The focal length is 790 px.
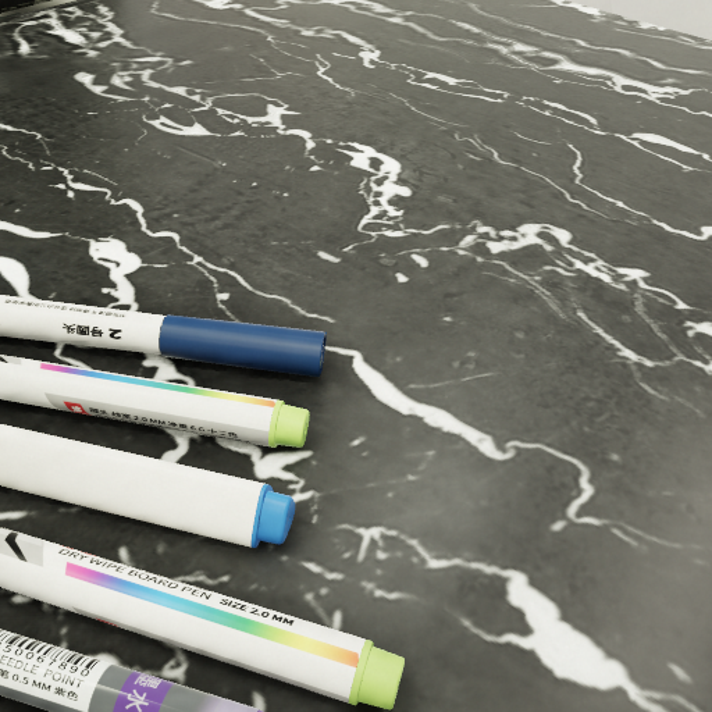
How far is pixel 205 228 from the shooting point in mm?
253

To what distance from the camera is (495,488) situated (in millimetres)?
180

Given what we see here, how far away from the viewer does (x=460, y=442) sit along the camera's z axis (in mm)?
190

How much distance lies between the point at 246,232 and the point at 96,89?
0.12m

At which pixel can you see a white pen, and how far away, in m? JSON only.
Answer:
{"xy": [95, 326], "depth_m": 0.198}

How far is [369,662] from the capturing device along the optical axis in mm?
136

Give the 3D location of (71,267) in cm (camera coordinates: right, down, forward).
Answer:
(-8.3, -2.6, 23.1)

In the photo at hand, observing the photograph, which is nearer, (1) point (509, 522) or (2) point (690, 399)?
(1) point (509, 522)

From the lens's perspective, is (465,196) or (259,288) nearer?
(259,288)

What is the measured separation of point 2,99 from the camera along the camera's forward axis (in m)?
0.31

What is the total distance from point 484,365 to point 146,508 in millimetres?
97

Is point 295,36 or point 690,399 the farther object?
point 295,36

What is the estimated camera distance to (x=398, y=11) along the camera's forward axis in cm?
43.1

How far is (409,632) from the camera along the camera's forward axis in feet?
0.50

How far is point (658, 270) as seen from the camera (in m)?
0.26

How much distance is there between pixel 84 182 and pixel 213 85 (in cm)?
9.5

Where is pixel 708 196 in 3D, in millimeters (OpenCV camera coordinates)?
(131, -59, 296)

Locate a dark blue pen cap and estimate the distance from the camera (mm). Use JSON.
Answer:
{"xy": [207, 348], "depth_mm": 198}

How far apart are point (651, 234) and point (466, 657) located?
0.18 m
